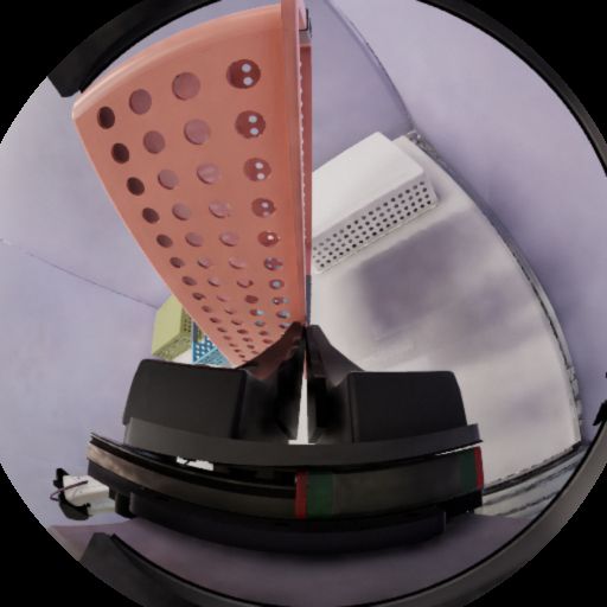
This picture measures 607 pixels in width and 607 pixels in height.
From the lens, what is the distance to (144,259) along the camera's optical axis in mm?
711

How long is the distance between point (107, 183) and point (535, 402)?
429 millimetres

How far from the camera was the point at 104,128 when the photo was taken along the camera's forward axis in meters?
0.042

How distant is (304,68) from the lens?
0.471ft

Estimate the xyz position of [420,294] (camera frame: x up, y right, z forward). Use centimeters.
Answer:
(1.4, 18.1, 33.6)

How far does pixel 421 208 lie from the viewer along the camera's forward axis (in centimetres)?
36.3

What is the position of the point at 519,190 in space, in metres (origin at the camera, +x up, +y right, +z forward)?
(0.145, 0.277, 0.187)

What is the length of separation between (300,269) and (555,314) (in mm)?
377

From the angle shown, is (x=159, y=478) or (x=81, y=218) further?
(x=81, y=218)

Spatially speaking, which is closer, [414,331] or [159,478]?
[159,478]

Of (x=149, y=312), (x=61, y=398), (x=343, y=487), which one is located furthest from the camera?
(x=149, y=312)

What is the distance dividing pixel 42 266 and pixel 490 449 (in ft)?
4.558

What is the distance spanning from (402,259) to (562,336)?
0.974 feet

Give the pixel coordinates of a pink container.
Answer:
(204,224)

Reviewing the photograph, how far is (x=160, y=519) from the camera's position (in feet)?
0.063

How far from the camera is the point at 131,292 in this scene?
2.787 ft

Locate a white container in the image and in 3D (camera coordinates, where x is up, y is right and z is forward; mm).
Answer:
[378,173], at (226, 131, 355)

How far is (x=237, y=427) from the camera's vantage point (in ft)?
0.099

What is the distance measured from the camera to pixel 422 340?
312 mm
